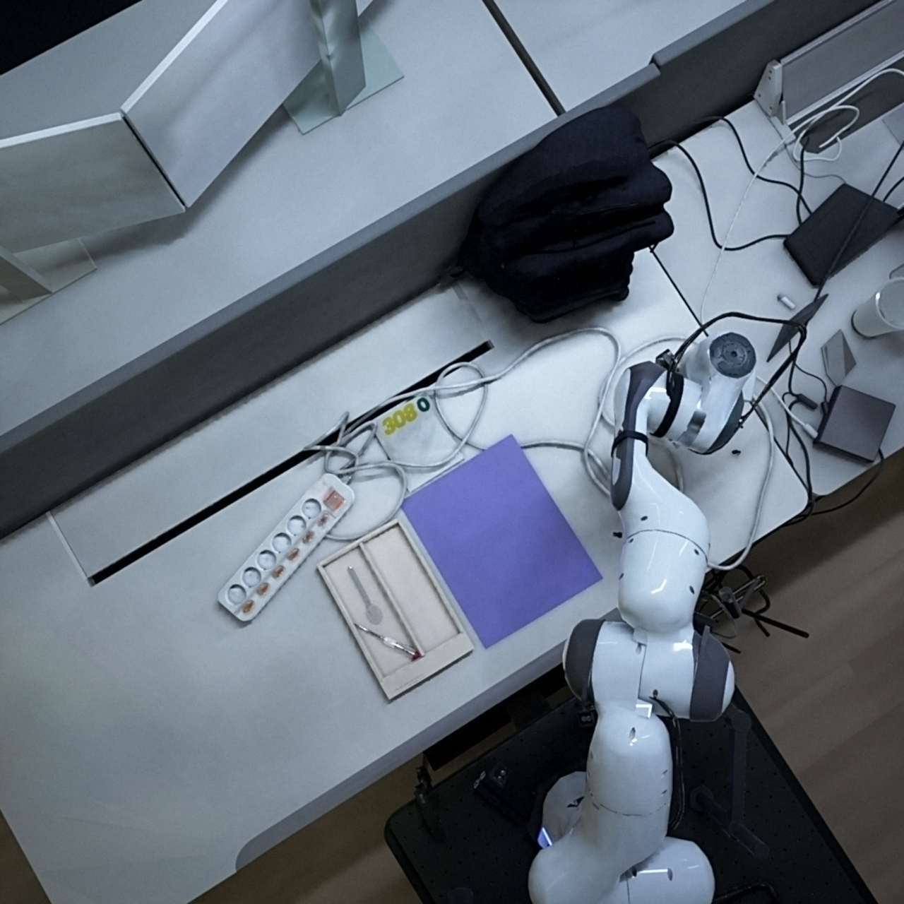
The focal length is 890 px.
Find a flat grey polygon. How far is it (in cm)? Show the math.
Location: (833, 363)
Edge pixels: (828, 339), (844, 377)
Size in pixels = √((844 − 828)² + (377 − 339)²) = 41 px
True size ≈ 8.0 cm
Depth = focal length × true size ÷ size in pixels = 890 × 8.0 ÷ 41 = 173.7 cm
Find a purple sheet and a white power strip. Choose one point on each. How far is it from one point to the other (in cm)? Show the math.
Purple sheet: at (489, 543), depth ≈ 168.9 cm
White power strip: at (258, 585), depth ≈ 162.8 cm
Offset across the image ≈ 43.4 cm
Depth offset = 168.9 − 162.8 = 6.1 cm
Straight-line distance = √(offset across the image² + depth offset²) = √(43.4² + 6.1²) = 43.8 cm
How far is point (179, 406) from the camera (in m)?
1.565
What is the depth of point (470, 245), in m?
1.552
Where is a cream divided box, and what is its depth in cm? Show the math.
Location: (414, 602)
Edge pixels: (356, 540), (432, 674)
Size in pixels = √((432 − 356)² + (674 − 540)²) = 154 px
True size ≈ 28.4 cm
Depth = focal length × true size ÷ size in pixels = 890 × 28.4 ÷ 154 = 164.1 cm
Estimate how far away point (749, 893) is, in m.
1.596
